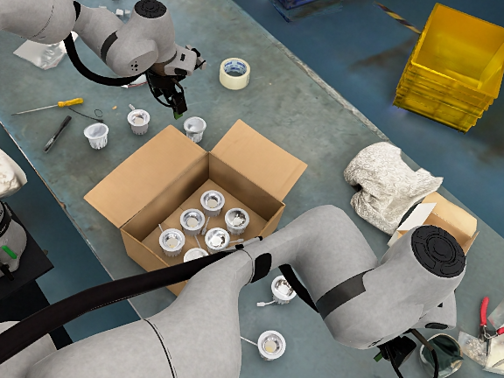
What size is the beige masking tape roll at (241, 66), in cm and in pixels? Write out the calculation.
True size: about 11.2 cm
Edge pixels: (234, 57), (234, 90)
Size in pixels = 90 - 57 = 33 px
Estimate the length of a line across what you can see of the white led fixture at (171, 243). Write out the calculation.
True size: about 7.4 cm
Edge pixels: (171, 228), (172, 257)
Size in pixels = sqrt((172 - 171)^2 + (257 - 228)^2) = 29 px
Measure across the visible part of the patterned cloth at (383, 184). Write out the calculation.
True size: about 22.1 cm
Edge pixels: (350, 162), (414, 205)
Size in pixels = sqrt((414 - 350)^2 + (205 - 162)^2) = 77 px
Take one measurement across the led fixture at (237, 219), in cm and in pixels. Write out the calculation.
True size: about 7.0 cm
Edge pixels: (237, 208), (237, 234)
Size in pixels = 234 - 208 = 26 px
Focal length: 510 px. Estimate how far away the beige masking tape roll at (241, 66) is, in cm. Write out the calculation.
Depth = focal length * true size / size in pixels = 510 * 11.2 / 33 = 173.1 cm
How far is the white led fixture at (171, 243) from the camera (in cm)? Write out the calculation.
Depth = focal length * true size / size in pixels = 510 * 7.4 / 29 = 130.1 cm
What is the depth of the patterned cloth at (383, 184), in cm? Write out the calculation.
Depth = focal length * true size / size in pixels = 510 * 22.1 / 77 = 146.4 cm
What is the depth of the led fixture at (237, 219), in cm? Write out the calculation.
Depth = focal length * true size / size in pixels = 510 * 7.0 / 26 = 137.3 cm
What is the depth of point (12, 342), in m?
0.436
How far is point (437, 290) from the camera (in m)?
0.573
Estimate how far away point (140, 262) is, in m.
1.293
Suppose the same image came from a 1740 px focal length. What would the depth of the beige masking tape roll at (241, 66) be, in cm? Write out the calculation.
Depth = focal length * true size / size in pixels = 1740 * 11.2 / 33 = 590.5 cm
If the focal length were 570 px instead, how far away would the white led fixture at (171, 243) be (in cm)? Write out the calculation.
Depth = focal length * true size / size in pixels = 570 * 7.4 / 29 = 145.4 cm
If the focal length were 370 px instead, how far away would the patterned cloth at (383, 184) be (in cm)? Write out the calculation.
Depth = focal length * true size / size in pixels = 370 * 22.1 / 77 = 106.2 cm
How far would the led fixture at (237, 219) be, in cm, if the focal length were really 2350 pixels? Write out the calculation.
Depth = focal length * true size / size in pixels = 2350 * 7.0 / 26 = 632.7 cm
